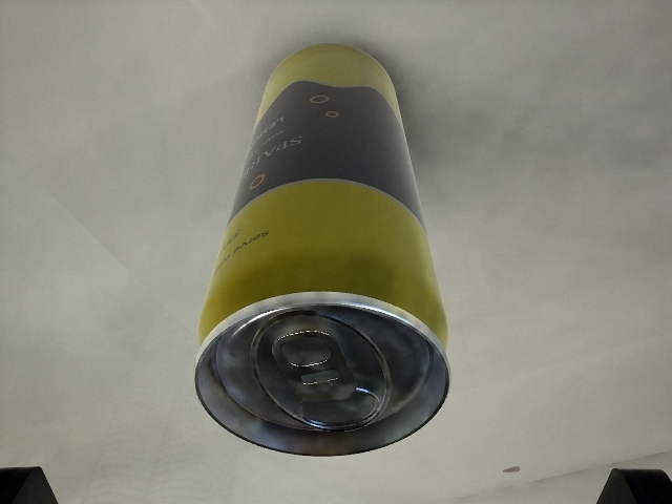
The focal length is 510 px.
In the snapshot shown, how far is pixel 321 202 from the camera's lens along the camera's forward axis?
0.364 feet

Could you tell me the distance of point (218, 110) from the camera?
0.221 m

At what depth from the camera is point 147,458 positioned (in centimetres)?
40.7

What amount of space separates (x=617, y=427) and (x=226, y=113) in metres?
0.359

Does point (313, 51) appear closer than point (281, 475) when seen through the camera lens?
Yes

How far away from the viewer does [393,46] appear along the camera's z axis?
0.670 ft

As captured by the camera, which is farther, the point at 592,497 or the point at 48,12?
the point at 592,497

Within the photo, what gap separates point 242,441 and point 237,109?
0.270 m

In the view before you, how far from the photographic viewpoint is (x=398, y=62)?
20.8cm

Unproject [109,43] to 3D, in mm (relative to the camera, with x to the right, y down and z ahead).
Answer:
(-90, -83, 203)

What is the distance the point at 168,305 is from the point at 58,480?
25.0 centimetres

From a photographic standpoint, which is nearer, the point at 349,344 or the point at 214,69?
the point at 349,344

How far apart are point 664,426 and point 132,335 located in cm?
38.4

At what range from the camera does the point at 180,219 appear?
0.258 metres

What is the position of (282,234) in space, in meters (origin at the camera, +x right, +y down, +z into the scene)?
(-0.011, -0.004, 0.104)

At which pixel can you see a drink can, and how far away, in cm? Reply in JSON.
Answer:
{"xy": [336, 177], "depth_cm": 11.9}

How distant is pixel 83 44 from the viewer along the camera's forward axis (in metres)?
0.203

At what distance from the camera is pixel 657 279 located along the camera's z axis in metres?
0.285
